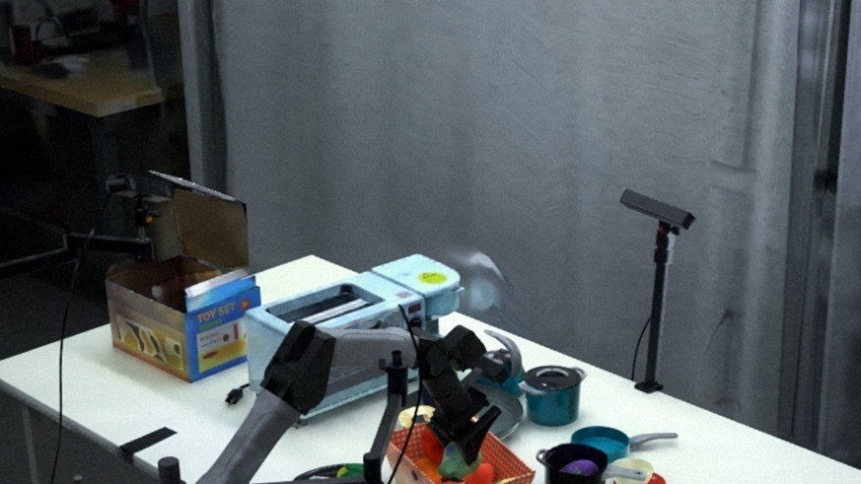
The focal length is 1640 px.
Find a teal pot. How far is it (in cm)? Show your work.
Position in the image: (558, 415)
Endpoints: (525, 407), (580, 392)
Size in the image = √((580 − 525)² + (407 − 392)²) = 57 px
Real size ≈ 11.4 cm
Distance from the camera = focal length × real size / size in the image = 1640 × 11.4 / 57 = 328.0 cm
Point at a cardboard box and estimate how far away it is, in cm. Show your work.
Position in the image: (207, 313)
Endpoints: (157, 367), (220, 194)
Size in the image = √((220 − 157)² + (367 − 194)²) = 184 px
Real size ≈ 39.3 cm
Distance from the camera = focal length × real size / size in the image = 1640 × 39.3 / 184 = 350.3 cm
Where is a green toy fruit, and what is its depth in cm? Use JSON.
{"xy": [452, 472], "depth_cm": 289.8}
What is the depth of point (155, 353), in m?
3.490
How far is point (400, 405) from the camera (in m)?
2.372
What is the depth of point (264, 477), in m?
3.071
